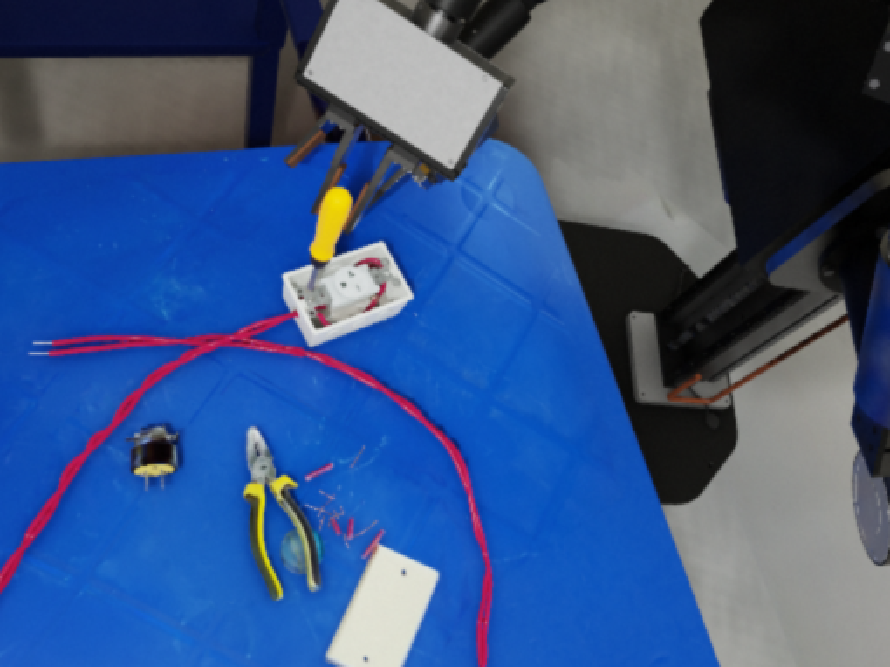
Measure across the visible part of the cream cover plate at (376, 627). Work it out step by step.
True size ≈ 6.9 cm
Opposite edges: (349, 601), (416, 630)
Size in pixels = √((416 - 349)² + (630 - 601)²) = 73 px
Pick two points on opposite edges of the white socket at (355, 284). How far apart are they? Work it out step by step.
True size ≈ 9.3 cm
Opposite edges: (303, 298), (392, 275)
Size in pixels = √((392 - 303)² + (298 - 275)²) = 92 px
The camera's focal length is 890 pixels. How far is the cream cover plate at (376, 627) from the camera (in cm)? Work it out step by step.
Distance from the camera = focal length × true size / size in pixels = 890 × 6.9 / 73 = 84.1 cm
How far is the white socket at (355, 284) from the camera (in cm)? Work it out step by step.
Distance from the camera = focal length × true size / size in pixels = 890 × 9.3 / 92 = 90.0 cm
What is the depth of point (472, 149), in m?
0.681
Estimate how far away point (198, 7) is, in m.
1.354
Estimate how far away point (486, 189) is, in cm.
104.8
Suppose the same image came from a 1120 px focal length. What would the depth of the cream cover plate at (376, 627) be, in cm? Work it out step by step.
Distance from the camera = focal length × true size / size in pixels = 1120 × 6.9 / 73 = 105.9 cm
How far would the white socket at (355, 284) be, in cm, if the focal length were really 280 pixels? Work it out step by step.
Distance from the camera = focal length × true size / size in pixels = 280 × 9.3 / 92 = 28.3 cm
